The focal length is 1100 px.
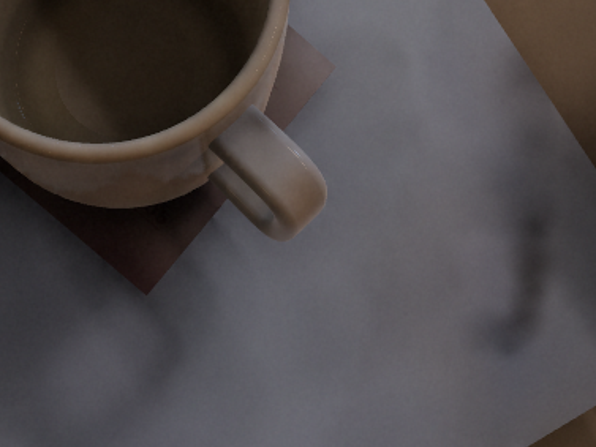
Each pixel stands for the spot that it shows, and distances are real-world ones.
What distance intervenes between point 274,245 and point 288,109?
4.0cm

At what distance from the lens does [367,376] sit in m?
0.312

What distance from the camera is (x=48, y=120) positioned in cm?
30.9

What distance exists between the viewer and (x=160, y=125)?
0.312 m

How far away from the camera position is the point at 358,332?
0.314 meters

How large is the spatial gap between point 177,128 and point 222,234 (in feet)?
0.270

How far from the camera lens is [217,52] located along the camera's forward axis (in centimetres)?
31.6

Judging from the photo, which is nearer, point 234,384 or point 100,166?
point 100,166

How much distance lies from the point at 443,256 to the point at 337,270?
0.031 m

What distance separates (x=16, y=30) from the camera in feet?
1.020

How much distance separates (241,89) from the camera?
9.40 inches

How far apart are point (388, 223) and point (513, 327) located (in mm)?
46

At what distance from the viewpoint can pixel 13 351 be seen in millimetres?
305

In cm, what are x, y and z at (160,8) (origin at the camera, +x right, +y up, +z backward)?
(-4.0, 6.3, -31.7)

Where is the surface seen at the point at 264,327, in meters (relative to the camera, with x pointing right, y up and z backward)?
(-0.009, -0.030, -0.312)

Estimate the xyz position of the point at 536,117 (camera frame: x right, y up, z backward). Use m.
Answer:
(0.070, 0.031, -0.327)

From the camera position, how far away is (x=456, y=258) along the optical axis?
31.9 cm

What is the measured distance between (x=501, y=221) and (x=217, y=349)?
90 millimetres

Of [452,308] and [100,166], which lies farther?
[452,308]

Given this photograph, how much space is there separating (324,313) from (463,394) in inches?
1.78
